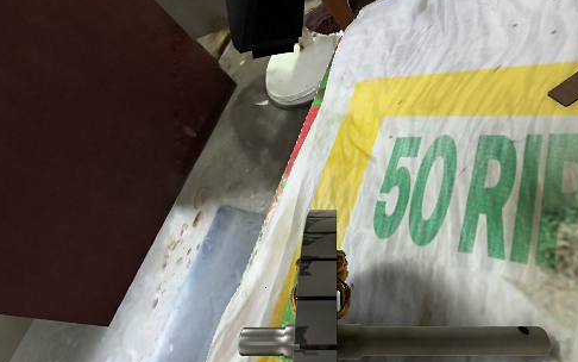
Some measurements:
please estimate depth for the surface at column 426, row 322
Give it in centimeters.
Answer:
16.9 cm
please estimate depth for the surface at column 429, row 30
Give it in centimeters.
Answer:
27.9 cm
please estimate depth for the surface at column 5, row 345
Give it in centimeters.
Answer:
129.5 cm
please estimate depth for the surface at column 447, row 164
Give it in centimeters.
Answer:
20.6 cm
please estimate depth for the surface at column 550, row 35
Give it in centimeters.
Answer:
20.2 cm
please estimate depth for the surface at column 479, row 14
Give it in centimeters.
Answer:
25.1 cm
